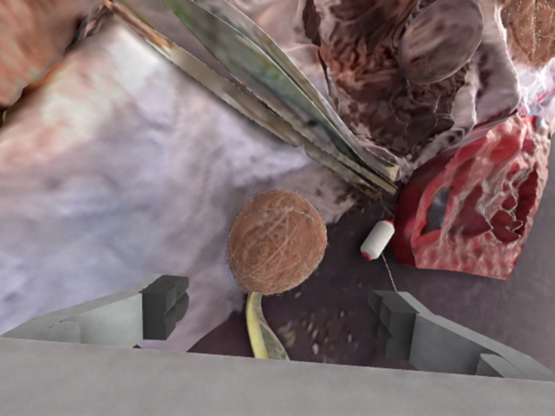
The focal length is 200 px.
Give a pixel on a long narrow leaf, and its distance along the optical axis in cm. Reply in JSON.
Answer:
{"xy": [261, 118], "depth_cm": 19.4}

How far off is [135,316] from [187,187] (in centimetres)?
11.9

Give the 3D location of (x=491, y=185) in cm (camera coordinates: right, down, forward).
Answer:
(30.3, -3.3, 28.3)

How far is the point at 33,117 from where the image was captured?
13.5 cm

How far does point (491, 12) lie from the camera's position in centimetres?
27.2

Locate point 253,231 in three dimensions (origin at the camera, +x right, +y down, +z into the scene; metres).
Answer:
(-0.015, 0.015, 0.124)

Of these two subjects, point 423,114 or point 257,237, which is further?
point 423,114

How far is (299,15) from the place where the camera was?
24.4 centimetres

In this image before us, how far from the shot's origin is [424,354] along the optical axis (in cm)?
6.5

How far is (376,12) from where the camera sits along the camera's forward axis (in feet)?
0.691

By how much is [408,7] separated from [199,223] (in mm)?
305

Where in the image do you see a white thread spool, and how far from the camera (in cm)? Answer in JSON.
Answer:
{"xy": [372, 241], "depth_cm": 23.7}

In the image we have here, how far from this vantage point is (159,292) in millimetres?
70

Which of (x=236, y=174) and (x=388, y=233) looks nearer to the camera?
(x=236, y=174)

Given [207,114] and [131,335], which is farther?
[207,114]

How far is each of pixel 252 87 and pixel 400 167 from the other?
19.4 centimetres

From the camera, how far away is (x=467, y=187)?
0.864 ft

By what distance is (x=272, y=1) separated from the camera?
0.214 meters

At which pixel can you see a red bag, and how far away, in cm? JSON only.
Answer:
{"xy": [466, 204], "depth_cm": 27.9}

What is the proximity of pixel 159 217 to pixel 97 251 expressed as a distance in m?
0.048
